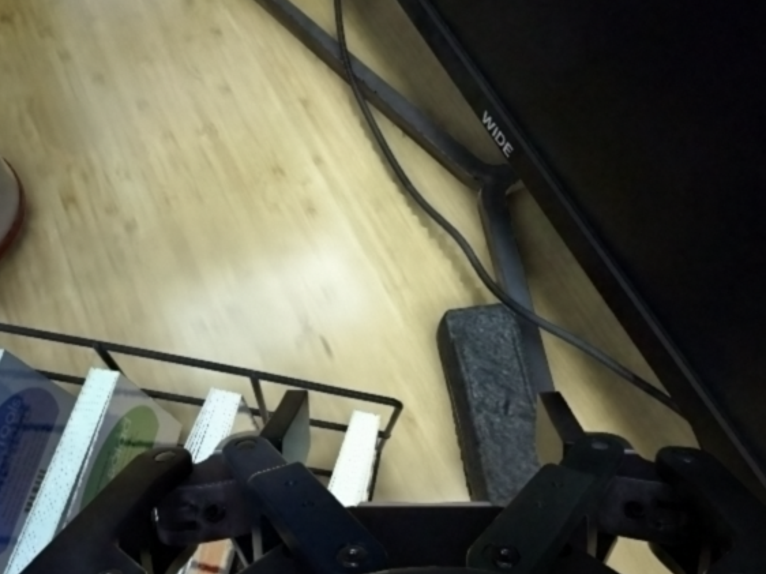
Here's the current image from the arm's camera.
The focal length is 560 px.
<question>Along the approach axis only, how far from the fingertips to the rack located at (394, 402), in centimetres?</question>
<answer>4.9 cm</answer>
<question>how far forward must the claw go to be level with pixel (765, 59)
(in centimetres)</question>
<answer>5.9 cm</answer>
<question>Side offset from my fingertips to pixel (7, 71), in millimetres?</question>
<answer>313 mm to the left</answer>
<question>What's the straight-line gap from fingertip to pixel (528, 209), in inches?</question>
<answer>11.0 in</answer>
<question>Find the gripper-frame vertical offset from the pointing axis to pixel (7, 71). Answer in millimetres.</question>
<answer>156 mm up</answer>
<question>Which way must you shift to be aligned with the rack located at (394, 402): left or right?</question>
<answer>Left</answer>
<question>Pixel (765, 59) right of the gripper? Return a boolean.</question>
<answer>True</answer>
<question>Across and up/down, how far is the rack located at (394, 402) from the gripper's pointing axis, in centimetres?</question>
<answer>1.2 cm to the left, 1.9 cm down</answer>
